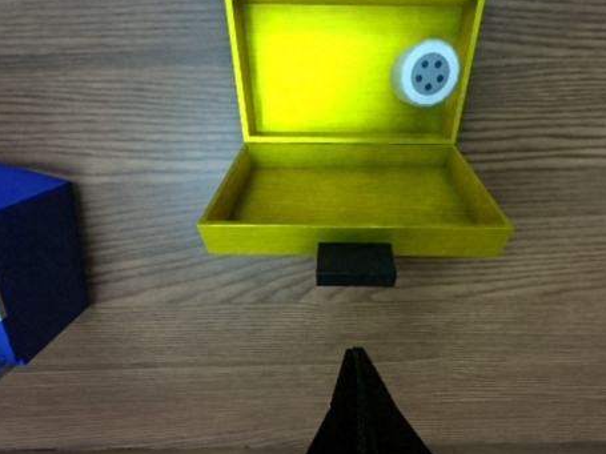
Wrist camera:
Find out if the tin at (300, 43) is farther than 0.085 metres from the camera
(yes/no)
yes
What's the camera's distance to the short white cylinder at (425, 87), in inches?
5.0 inches
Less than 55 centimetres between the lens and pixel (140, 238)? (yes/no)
yes
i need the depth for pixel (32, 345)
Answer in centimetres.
23.1 centimetres
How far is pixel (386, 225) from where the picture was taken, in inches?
4.1 inches
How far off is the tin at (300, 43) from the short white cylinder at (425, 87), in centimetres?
7.5 centimetres
